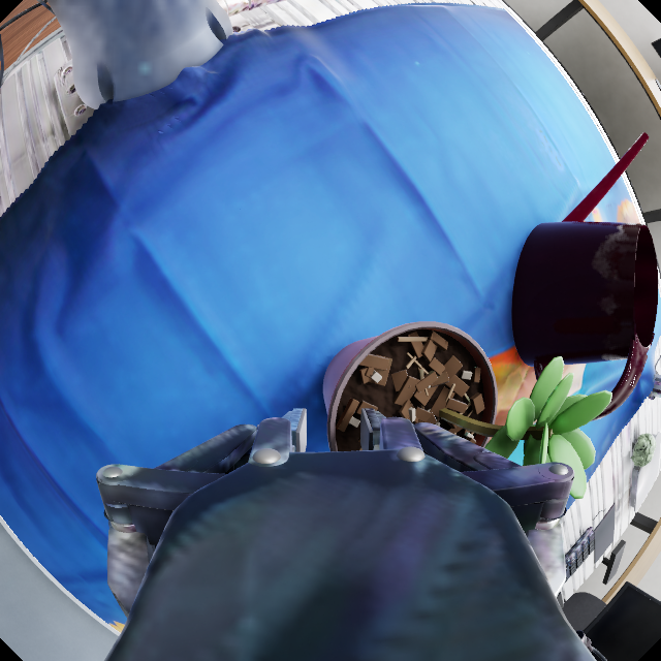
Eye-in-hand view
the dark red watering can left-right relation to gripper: Right
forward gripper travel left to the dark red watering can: 5.0cm
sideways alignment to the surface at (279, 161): 4.6cm to the left
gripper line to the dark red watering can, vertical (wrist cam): 8.1cm up
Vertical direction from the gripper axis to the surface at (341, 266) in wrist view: Up
